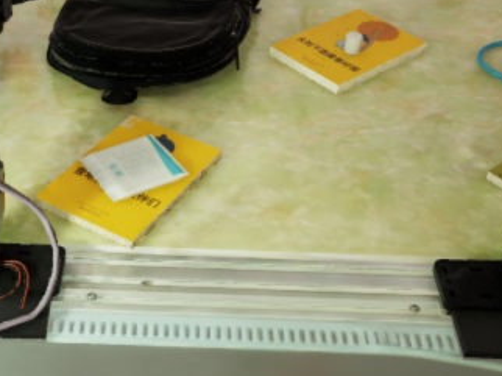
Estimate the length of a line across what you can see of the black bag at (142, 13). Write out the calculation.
Physical size ≈ 28.6 cm
Endpoints: (62, 5), (250, 24)
Apparent size = √((250 - 62)² + (24 - 5)²) = 189 px
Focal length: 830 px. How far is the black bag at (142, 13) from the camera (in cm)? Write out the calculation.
Distance from the camera = focal length × physical size / apparent size = 830 × 28.6 / 189 = 125.6 cm
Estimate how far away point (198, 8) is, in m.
1.255
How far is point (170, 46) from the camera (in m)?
1.156
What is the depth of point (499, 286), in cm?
89.6
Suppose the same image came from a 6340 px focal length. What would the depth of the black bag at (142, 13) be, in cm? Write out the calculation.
Distance from the camera = focal length × physical size / apparent size = 6340 × 28.6 / 189 = 959.4 cm
